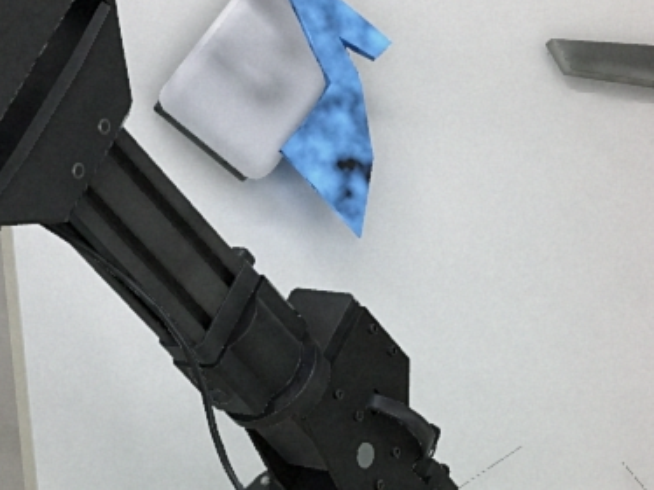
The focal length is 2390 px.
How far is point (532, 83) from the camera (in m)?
1.363
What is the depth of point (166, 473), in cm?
121.9
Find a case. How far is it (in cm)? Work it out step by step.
Location: (294, 98)
Opposite edges: (210, 26), (372, 153)
Size in pixels = √((372 - 210)² + (153 - 26)²) = 206 px
Actual size ≈ 10.9 cm
Distance = focal length · actual size / size in pixels = 2390 · 10.9 / 206 = 126.5 cm
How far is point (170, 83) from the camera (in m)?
1.253
